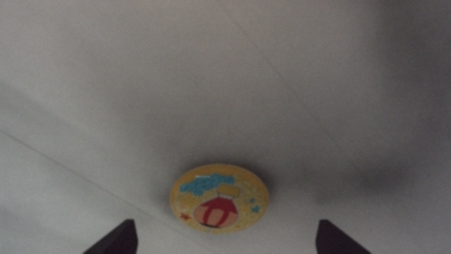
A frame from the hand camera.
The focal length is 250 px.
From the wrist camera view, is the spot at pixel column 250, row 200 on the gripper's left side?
no

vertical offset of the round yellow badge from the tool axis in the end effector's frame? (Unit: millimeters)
up 11 mm

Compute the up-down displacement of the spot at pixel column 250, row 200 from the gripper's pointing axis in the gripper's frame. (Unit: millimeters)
up 9 mm

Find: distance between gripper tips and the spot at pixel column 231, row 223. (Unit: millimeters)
approx. 12 mm

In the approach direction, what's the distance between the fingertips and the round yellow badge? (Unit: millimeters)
approx. 7 mm

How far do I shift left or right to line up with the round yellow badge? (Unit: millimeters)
left 9 mm

